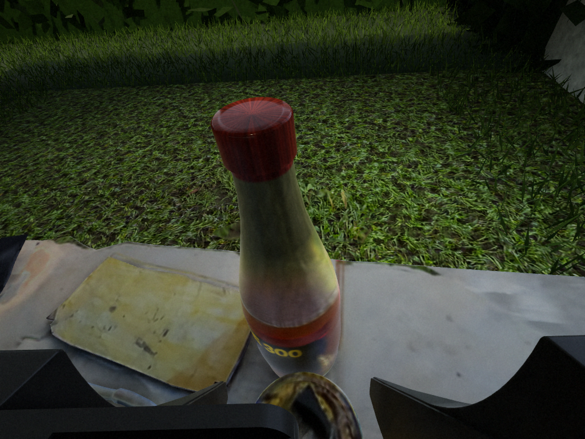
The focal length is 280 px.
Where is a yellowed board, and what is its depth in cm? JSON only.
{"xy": [169, 335], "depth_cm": 25.5}
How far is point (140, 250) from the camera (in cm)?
34.5
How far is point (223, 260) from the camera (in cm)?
32.1
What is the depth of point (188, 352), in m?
0.243
